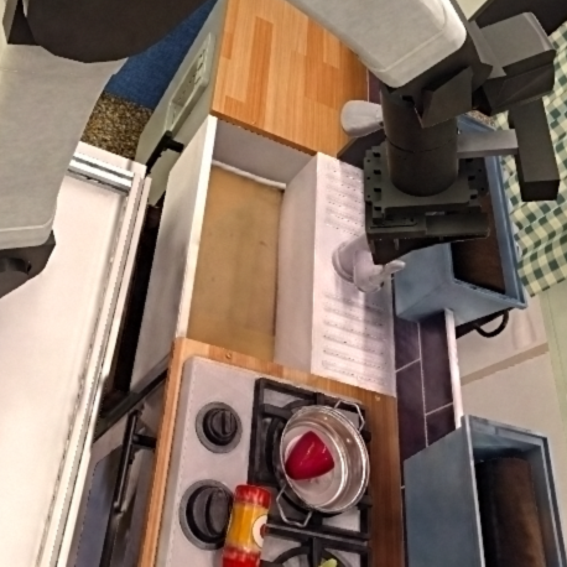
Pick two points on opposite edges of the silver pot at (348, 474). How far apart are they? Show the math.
True size ≈ 9.6 cm
Opposite edges: (313, 405), (325, 512)
Size in the image = √((325 - 313)² + (512 - 405)²) = 108 px
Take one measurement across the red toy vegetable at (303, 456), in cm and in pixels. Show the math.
True size ≈ 3.6 cm
Opposite edges: (293, 446), (321, 475)
Size in the image = √((321 - 293)² + (475 - 446)²) = 40 px
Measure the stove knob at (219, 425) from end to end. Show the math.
True size ≈ 3.5 cm
Opposite edges: (219, 407), (219, 445)
Size in the image = 445 - 407 = 38 px
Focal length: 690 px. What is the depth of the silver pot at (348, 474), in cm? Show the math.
Depth = focal length × true size / size in the image = 690 × 9.6 / 108 = 61.3 cm
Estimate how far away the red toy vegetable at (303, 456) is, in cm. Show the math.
Depth = focal length × true size / size in the image = 690 × 3.6 / 40 = 62.1 cm
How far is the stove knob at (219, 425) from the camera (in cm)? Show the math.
Depth = focal length × true size / size in the image = 690 × 3.5 / 38 = 63.6 cm
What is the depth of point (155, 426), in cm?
72.1
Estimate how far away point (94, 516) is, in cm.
82.5
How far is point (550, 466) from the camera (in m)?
0.63
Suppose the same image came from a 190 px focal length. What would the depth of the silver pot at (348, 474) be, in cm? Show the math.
Depth = focal length × true size / size in the image = 190 × 9.6 / 108 = 16.9 cm
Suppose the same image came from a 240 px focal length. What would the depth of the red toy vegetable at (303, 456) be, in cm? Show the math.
Depth = focal length × true size / size in the image = 240 × 3.6 / 40 = 21.6 cm
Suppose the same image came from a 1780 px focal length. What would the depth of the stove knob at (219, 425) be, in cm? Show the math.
Depth = focal length × true size / size in the image = 1780 × 3.5 / 38 = 163.9 cm
